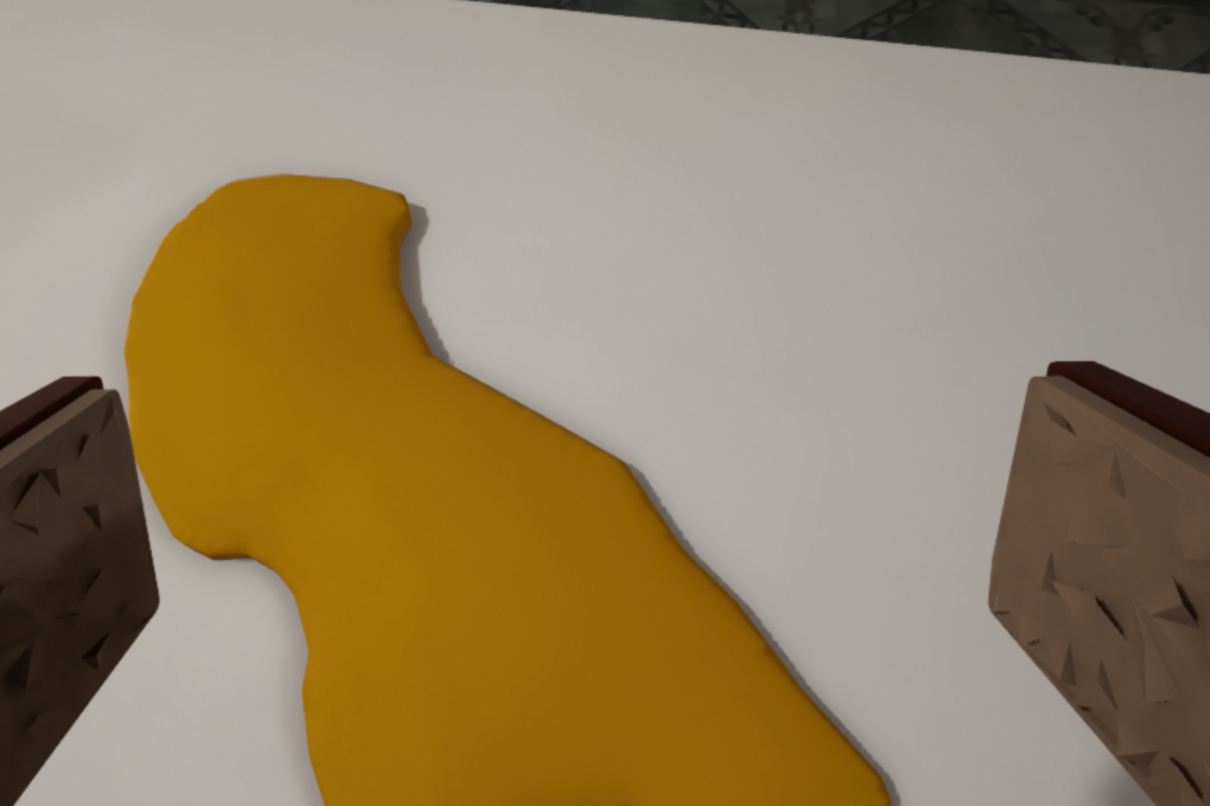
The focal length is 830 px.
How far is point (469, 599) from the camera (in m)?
0.298
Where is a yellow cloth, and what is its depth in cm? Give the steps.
Position in the image: (490, 713)
Edge pixels: (307, 737), (632, 472)
Size in the image = sqrt((632 - 307)^2 + (737 - 472)^2) = 419 px
Physical size: about 15.4 cm
Distance from the camera = focal length * physical size / size in the image = 830 * 15.4 / 419 = 30.5 cm
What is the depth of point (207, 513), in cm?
32.5
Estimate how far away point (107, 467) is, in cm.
6.9
